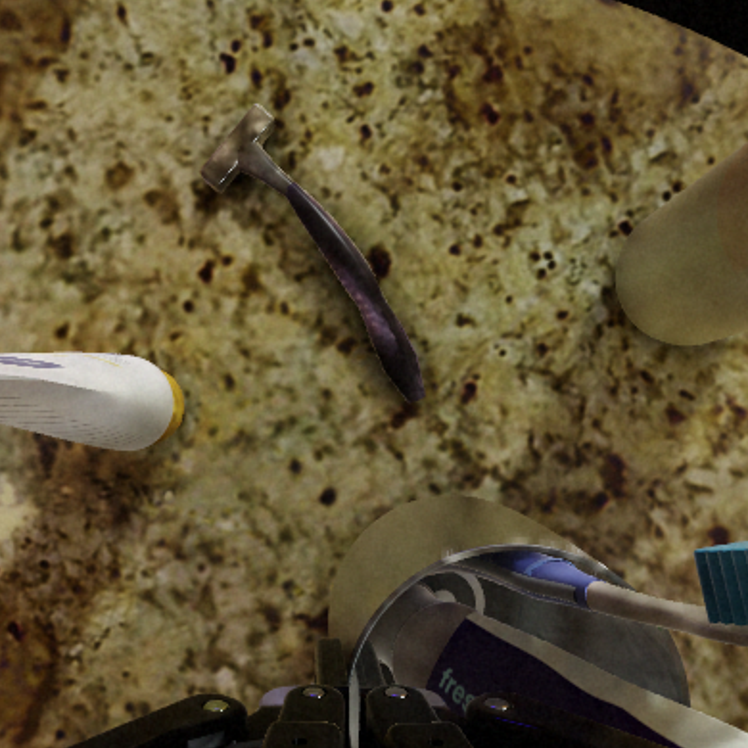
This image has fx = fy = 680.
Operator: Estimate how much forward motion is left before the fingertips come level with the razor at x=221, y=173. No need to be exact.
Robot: Approx. 8 cm.
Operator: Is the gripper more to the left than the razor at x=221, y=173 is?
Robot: No
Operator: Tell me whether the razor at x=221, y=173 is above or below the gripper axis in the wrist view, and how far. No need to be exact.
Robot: Should be 16 cm up.
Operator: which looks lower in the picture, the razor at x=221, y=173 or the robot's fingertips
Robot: The robot's fingertips are lower in the picture.
